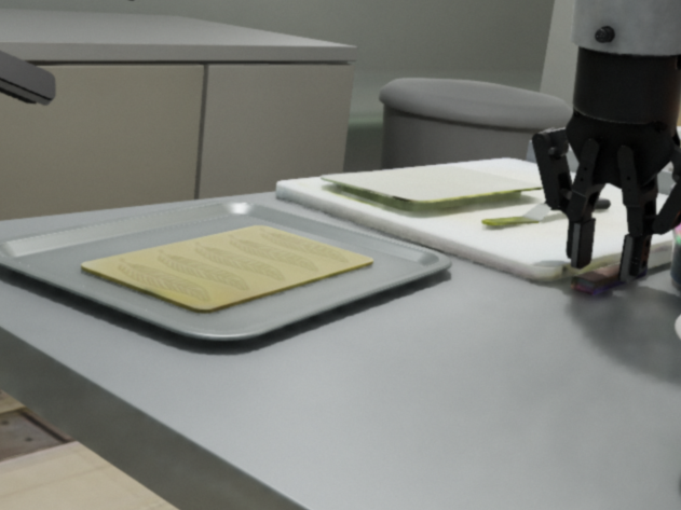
Say the depth of the steel tray at (95,239). Answer: 788 mm
How far from the camera would you say pixel (526,193) is? Answer: 1093 mm
The rounded rectangular slab at (447,189) from the steel tray at (95,239), distance? Answer: 356 mm
the depth at the rounded rectangular slab at (447,189)? Answer: 998 mm
Pixel (155,468) is how far from the camera? Answer: 516 mm
Give the range difference of the yellow silicone leaf mould at (266,250) relative to pixel (244,396). Answer: 251 mm
